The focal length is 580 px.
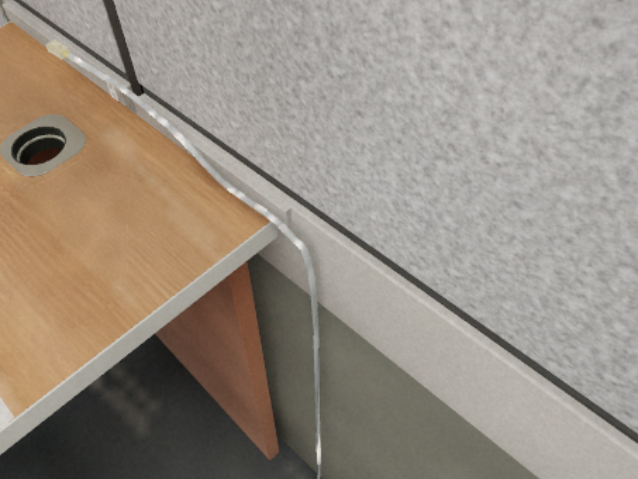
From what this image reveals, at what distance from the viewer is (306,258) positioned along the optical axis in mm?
503

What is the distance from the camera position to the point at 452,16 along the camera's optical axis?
270 millimetres

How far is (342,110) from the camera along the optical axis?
36.7 centimetres

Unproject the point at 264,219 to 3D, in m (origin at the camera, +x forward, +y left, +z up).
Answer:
(0.505, 0.048, 0.018)

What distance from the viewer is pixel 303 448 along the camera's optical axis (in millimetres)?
1040

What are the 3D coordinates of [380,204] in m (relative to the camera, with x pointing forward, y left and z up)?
(0.402, -0.042, 0.023)

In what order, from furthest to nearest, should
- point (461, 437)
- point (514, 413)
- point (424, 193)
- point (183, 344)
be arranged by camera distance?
point (183, 344) > point (461, 437) > point (514, 413) > point (424, 193)

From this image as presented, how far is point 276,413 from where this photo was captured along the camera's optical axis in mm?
1018

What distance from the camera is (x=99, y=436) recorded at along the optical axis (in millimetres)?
1120

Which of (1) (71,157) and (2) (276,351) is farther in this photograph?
(2) (276,351)

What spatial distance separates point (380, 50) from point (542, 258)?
0.142 meters

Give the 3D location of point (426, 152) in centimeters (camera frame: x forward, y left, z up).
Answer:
(33.9, -6.0, 4.9)

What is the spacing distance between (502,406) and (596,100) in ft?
0.882

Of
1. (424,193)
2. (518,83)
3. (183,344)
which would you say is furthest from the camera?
(183,344)

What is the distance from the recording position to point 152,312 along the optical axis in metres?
0.449

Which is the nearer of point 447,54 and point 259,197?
point 447,54

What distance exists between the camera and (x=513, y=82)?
0.270 metres

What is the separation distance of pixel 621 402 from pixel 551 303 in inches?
2.93

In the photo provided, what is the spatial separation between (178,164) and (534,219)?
34.2cm

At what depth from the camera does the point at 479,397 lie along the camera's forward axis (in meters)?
0.462

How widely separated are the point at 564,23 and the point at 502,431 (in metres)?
0.335

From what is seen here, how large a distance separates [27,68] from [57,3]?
9.2 cm

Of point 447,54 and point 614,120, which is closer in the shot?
point 614,120
